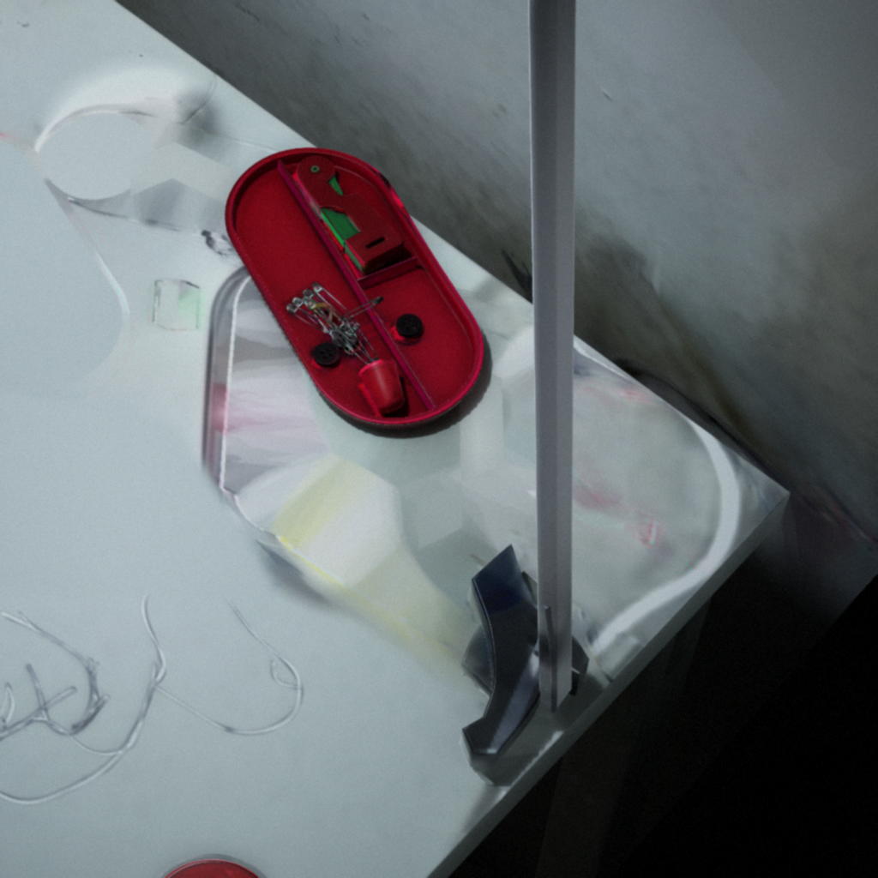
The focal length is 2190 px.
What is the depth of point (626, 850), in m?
1.19
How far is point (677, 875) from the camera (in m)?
0.86
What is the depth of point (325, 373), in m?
0.89
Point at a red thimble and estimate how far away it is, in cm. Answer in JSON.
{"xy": [384, 399], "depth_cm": 87.0}
